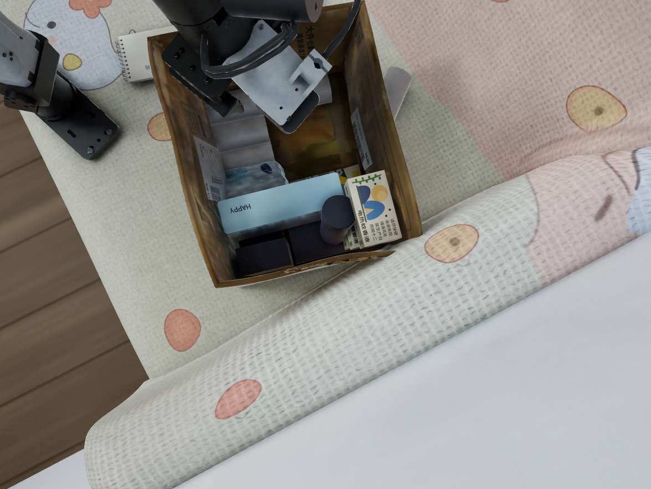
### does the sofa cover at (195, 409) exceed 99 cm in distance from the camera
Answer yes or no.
No

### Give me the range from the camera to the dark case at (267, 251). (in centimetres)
57.1 cm

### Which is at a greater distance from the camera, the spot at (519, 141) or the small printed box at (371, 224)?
The spot at (519, 141)

